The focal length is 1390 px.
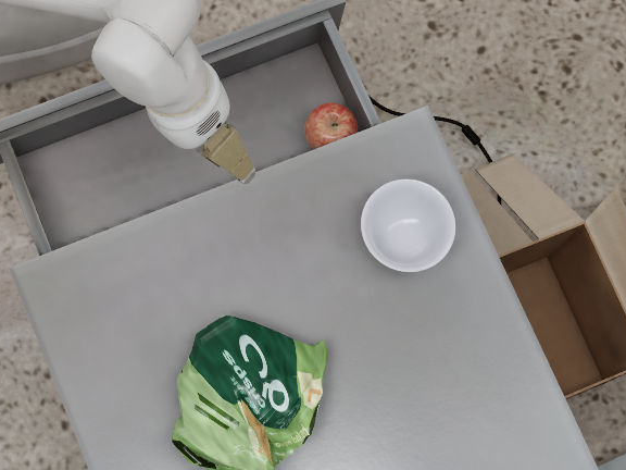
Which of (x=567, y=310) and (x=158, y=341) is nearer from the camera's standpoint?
(x=158, y=341)

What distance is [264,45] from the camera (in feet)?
6.72

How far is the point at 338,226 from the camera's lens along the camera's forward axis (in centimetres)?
183.8

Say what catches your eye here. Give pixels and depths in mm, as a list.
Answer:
- white bowl [421, 235]: 1832 mm
- green chip bag [245, 417]: 1706 mm

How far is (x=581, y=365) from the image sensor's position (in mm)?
2624

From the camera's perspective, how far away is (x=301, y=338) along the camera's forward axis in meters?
1.80

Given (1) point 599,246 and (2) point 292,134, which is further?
(1) point 599,246

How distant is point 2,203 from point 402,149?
1.02 m

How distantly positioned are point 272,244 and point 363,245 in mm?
121

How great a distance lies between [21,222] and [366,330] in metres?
1.02

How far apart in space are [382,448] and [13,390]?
0.99m

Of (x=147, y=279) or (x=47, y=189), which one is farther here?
(x=47, y=189)

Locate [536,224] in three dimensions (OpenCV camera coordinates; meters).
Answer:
(0.389, -0.018, 2.409)

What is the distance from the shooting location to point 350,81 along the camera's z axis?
6.687ft

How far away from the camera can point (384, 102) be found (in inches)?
107.09

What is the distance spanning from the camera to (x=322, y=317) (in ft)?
5.93

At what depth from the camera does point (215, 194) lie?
6.021 feet

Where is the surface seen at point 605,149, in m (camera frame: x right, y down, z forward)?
(0.580, -0.169, 2.735)
